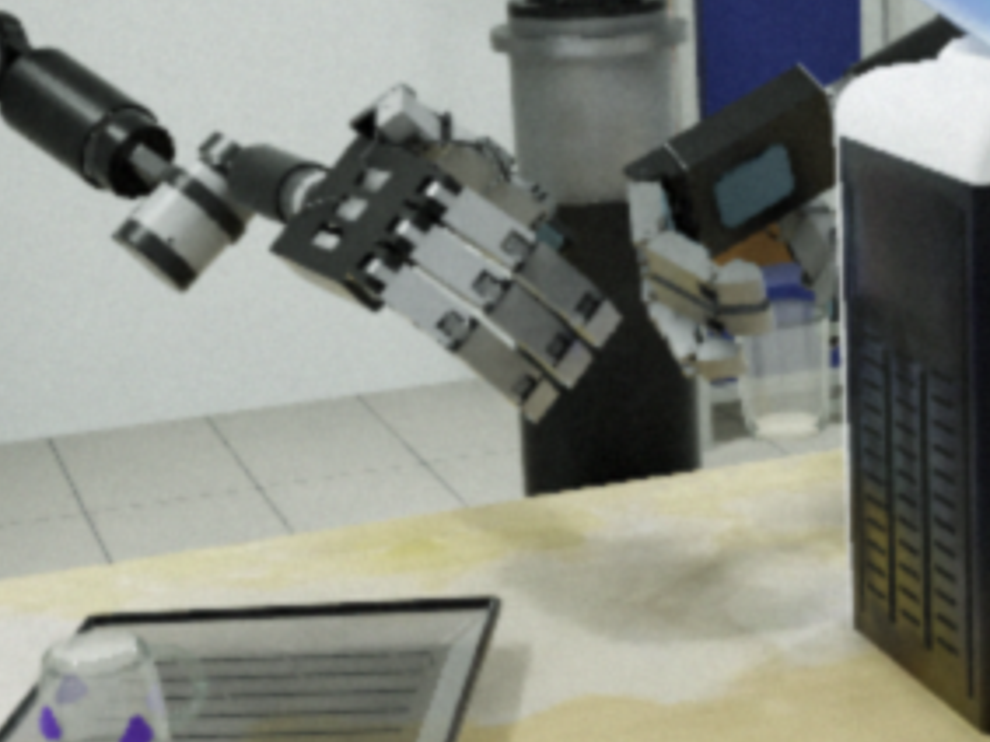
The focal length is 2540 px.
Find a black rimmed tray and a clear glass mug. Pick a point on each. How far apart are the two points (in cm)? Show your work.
Black rimmed tray: pixel (271, 715), depth ~ 152.9 cm
Clear glass mug: pixel (85, 684), depth ~ 142.0 cm
Gap in the image plane ~ 9.0 cm
Depth gap = 152.9 - 142.0 = 10.9 cm
Total distance = sqrt(gap in the image plane**2 + depth gap**2) = sqrt(9.0**2 + 10.9**2) = 14.1 cm
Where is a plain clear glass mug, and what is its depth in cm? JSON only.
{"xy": [771, 411], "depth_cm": 178.7}
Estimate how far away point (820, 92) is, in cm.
180.5
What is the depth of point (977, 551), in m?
1.452
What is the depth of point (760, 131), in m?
1.797
